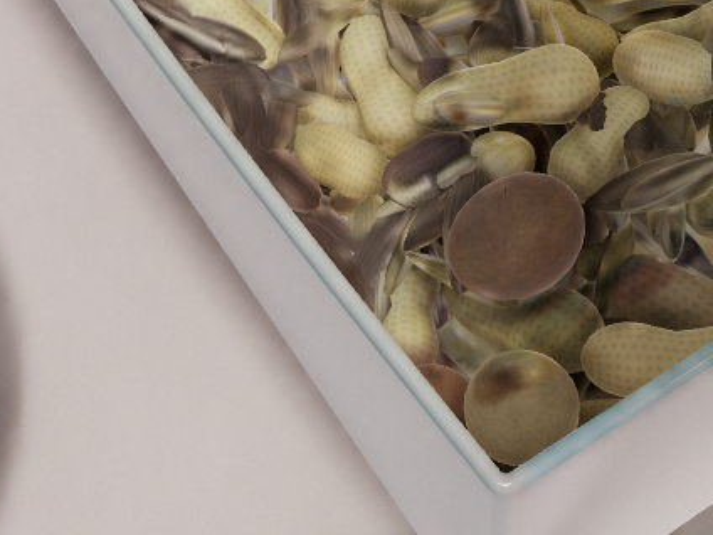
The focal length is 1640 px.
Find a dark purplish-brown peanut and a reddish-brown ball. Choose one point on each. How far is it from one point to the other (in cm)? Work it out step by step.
Dark purplish-brown peanut: at (411, 164), depth ≈ 27.6 cm
Reddish-brown ball: at (522, 211), depth ≈ 26.1 cm
Offset in the image plane ≈ 1.8 cm
Depth offset = 27.6 - 26.1 = 1.5 cm
Distance = √(offset in the image plane² + depth offset²) = √(1.8² + 1.5²) = 2.3 cm
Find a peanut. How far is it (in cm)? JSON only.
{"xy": [599, 152], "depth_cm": 27.1}
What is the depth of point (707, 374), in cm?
18.4
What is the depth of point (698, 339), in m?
0.260
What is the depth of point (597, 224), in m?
0.276
